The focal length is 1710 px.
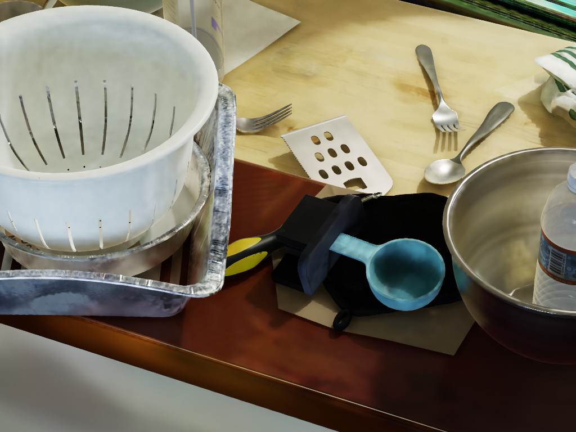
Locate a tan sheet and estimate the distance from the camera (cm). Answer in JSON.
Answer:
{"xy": [426, 329], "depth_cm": 155.2}

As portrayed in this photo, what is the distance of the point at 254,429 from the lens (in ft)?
5.488

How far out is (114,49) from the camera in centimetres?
166.0

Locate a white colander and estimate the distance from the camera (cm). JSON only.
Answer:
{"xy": [76, 222], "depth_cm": 152.6}

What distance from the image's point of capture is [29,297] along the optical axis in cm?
155.0

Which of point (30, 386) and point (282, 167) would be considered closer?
point (30, 386)

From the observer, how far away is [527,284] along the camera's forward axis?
5.231 ft

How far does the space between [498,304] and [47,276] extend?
1.289ft

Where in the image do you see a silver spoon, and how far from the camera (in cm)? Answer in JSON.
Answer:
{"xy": [436, 170], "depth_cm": 195.4}

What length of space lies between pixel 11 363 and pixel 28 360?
1.04 inches

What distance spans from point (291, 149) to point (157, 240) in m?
0.420

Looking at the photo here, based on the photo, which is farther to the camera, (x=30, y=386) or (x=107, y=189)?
(x=30, y=386)

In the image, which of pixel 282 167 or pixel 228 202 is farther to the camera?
pixel 282 167

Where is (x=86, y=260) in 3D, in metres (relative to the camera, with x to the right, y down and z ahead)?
(-0.182, 0.040, 1.549)

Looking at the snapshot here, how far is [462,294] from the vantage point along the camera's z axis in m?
1.494

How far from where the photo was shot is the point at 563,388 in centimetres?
150.1

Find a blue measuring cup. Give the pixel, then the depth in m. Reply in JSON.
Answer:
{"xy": [395, 278], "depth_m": 1.586}

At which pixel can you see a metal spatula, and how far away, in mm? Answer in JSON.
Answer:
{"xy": [300, 150], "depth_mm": 1958}

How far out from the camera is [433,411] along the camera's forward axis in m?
1.483

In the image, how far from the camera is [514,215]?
159.3 centimetres

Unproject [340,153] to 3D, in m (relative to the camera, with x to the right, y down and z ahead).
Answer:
(0.060, -0.072, 1.963)

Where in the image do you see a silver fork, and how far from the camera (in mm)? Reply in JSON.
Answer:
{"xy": [440, 120], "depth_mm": 2026}

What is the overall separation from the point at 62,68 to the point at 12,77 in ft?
0.168
